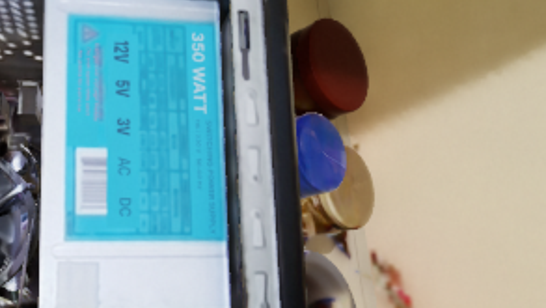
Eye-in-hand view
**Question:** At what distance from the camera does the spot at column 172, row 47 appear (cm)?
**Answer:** Roughly 19.0 cm.

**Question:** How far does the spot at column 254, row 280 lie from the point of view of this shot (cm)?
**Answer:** That's 16.2 cm.

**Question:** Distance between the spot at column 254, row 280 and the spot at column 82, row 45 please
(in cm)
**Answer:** They're about 11.3 cm apart.

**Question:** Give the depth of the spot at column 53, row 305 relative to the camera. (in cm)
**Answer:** That's 14.3 cm.

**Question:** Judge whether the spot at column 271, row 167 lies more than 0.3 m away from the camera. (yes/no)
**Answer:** No

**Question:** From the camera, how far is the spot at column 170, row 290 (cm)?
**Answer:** The spot at column 170, row 290 sits about 16.1 cm away.

